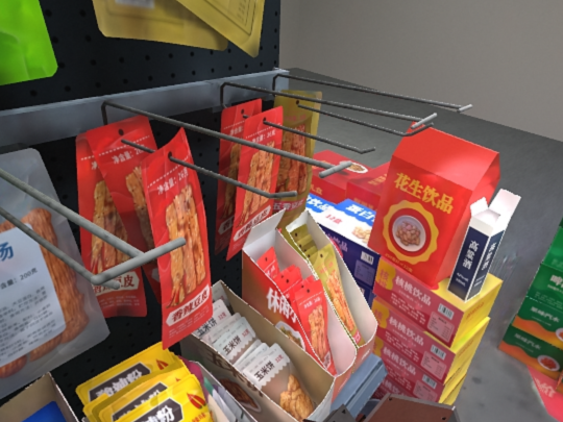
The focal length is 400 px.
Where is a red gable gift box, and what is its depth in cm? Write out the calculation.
Location: (437, 216)
Edges: (399, 267), (459, 138)
Size in the image = √((459 − 399)² + (267 − 138)²) = 142 px
Actual size ≈ 36.8 cm
Distance from the camera = focal length × actual size ÷ size in the image = 400 × 36.8 ÷ 142 = 103.7 cm
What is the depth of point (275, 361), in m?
0.603
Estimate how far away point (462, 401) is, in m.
1.655
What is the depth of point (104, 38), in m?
0.396
